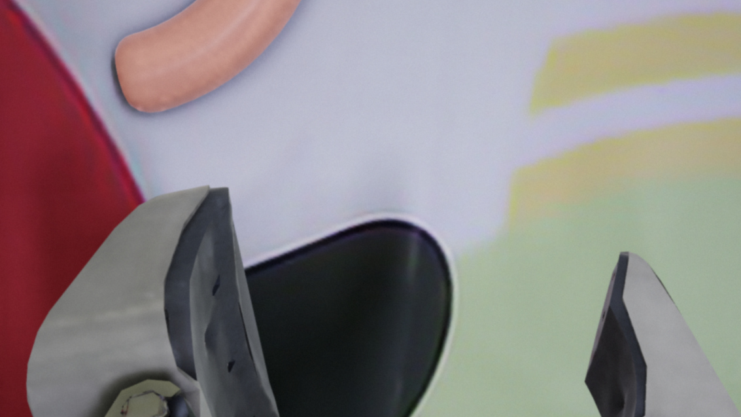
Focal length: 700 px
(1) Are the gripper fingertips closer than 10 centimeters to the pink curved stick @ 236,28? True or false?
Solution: true
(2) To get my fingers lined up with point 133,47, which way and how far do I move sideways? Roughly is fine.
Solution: 7 centimeters left
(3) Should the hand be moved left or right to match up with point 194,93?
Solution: left
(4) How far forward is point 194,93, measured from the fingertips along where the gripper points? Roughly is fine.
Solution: approximately 6 centimeters
